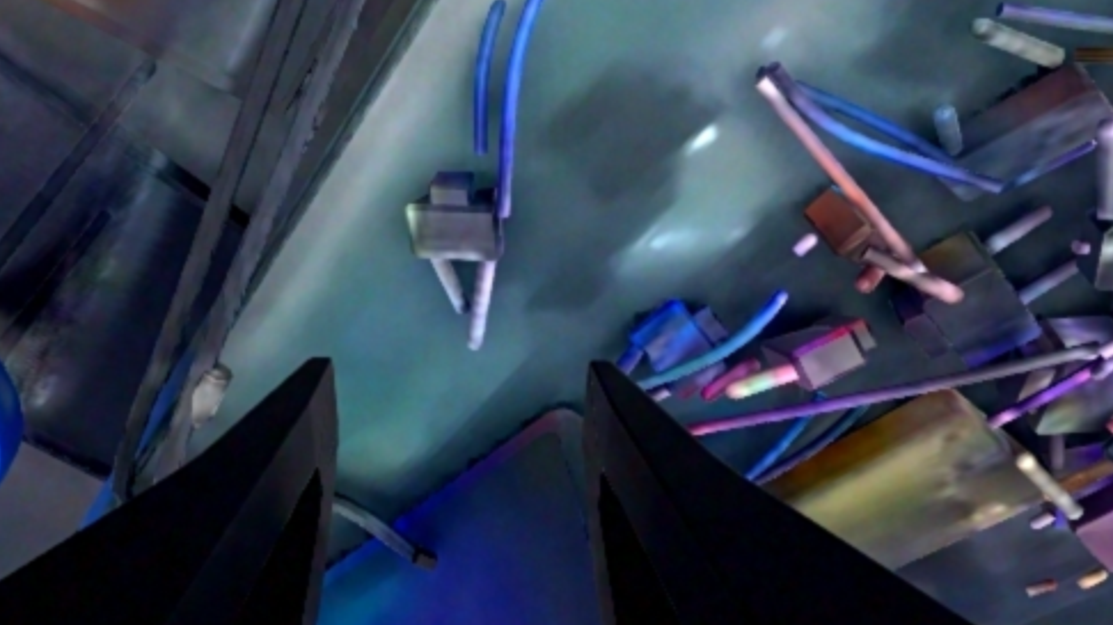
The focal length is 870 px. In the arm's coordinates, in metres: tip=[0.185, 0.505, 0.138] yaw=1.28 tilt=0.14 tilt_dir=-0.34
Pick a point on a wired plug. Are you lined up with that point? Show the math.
Wired plug: pixel (468, 211)
Where the gripper would land: (463, 163)
Error right in the picture ≈ 0.001 m
Error up in the picture ≈ -0.005 m
Picture right, in the arm's axes = (cos(yaw), sin(yaw)) = (cos(1.28), sin(1.28)) = (0.287, 0.958)
Picture up, in the arm's axes = (-sin(yaw), cos(yaw)) = (-0.958, 0.287)
Move = error right × picture right + error up × picture up = 0.001 × (0.287, 0.958) + (-0.005) × (-0.958, 0.287) = (0.005, 0.000) m
Goal = tip + move = (0.185, 0.505) + (0.005, 0.000) = (0.190, 0.505) m
Distance to move = √(0.005² + 0.000²) = 0.005 m
Lined up (within 0.02 m)? 0.005 < 0.02, so yes
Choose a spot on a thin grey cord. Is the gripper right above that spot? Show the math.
Thin grey cord: pixel (207, 394)
Where the gripper would land: (463, 163)
Error right in the picture ≈ -0.046 m
Error up in the picture ≈ -0.029 m
Picture right, in the arm's axes = (cos(yaw), sin(yaw)) = (cos(1.28), sin(1.28)) = (0.287, 0.958)
Picture up, in the arm's axes = (-sin(yaw), cos(yaw)) = (-0.958, 0.287)
Move = error right × picture right + error up × picture up = -0.046 × (0.287, 0.958) + (-0.029) × (-0.958, 0.287) = (0.015, -0.052) m
Goal = tip + move = (0.185, 0.505) + (0.015, -0.052) = (0.200, 0.453) m
Distance to move = √(0.015² + (-0.052)²) = 0.054 m
Lined up (within 0.02 m)? 0.054 ≥ 0.02, so no
